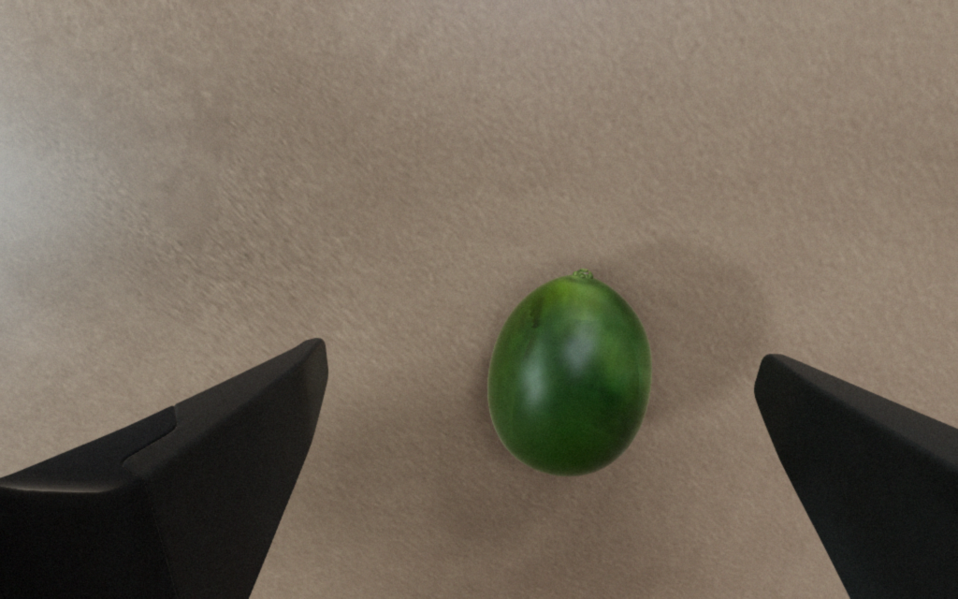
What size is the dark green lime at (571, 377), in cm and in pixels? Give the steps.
Physical span ≈ 6.8 cm
Edge pixels: (512, 455), (628, 303)
Apparent span = √((628 − 512)² + (455 − 303)²) = 191 px
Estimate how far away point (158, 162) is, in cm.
21.2
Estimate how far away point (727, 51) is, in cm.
19.1
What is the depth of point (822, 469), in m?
0.086
